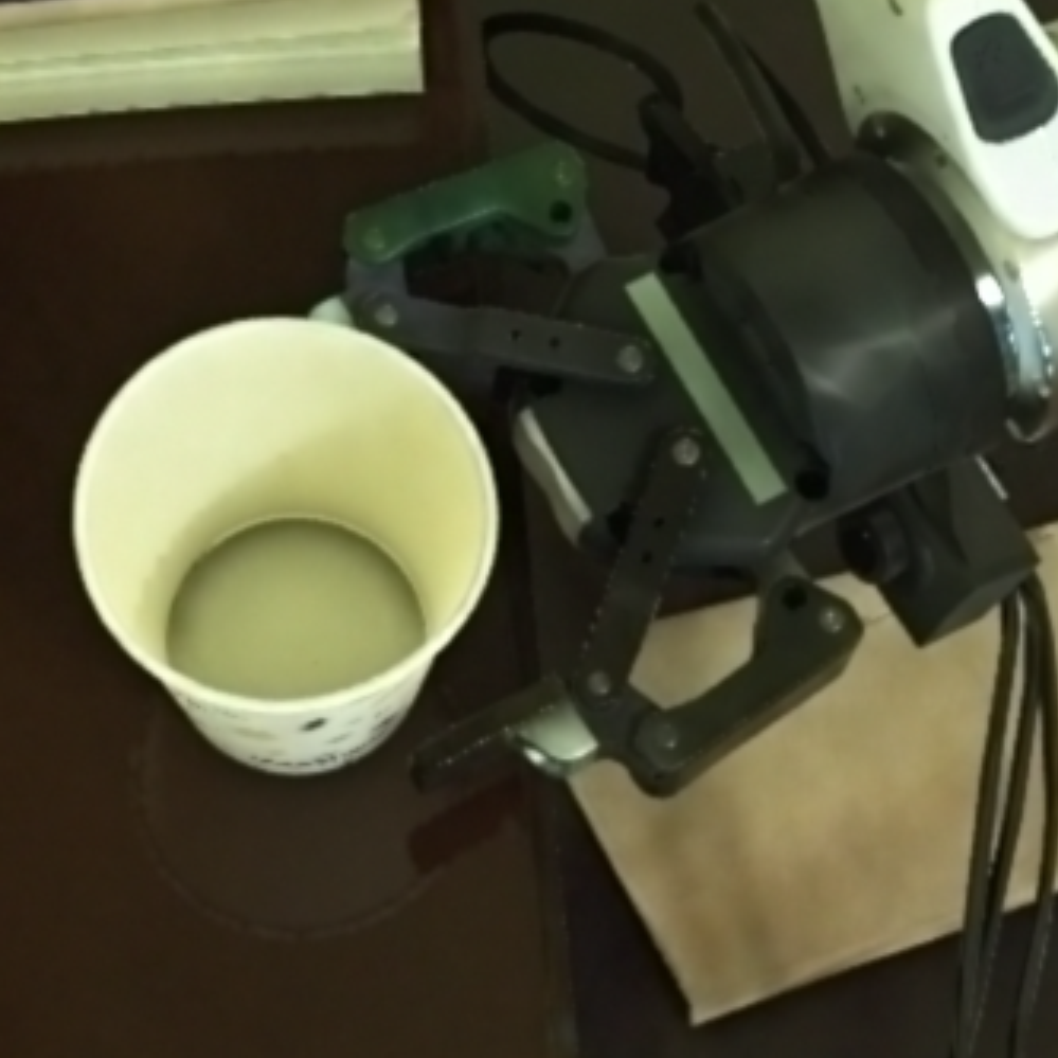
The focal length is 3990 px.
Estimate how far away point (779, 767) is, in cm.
120.0
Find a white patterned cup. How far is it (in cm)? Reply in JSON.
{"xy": [309, 484], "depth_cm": 93.3}
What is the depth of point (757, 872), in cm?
118.4
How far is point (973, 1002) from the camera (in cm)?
104.6
